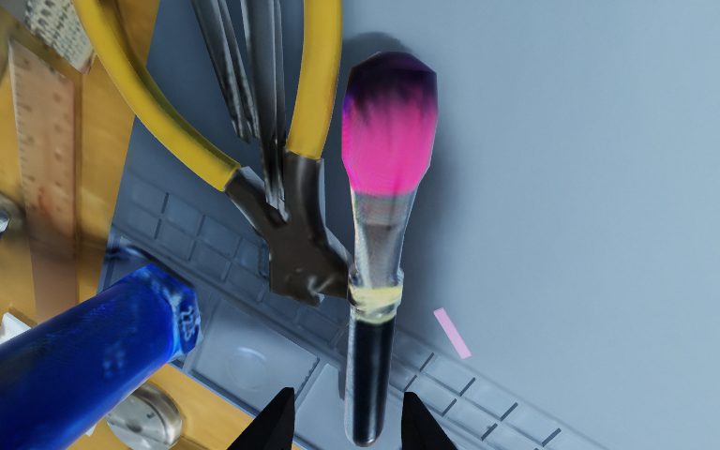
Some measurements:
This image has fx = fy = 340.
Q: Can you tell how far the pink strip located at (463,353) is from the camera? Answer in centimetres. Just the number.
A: 10.8
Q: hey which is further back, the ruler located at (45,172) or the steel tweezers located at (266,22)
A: ruler
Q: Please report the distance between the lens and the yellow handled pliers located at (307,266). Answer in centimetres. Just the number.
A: 10.6
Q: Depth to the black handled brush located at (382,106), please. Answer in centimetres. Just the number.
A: 7.2
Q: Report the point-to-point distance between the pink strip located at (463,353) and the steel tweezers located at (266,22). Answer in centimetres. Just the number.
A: 11.1
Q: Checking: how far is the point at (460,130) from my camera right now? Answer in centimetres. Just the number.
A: 9.0
